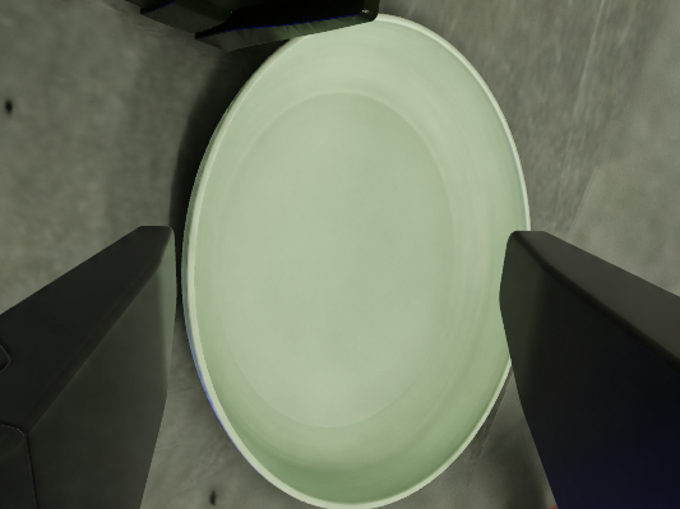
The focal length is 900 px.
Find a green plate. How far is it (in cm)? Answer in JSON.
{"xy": [391, 350], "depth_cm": 39.7}
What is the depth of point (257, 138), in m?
0.342
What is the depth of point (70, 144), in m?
0.298
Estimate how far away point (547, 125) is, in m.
0.474
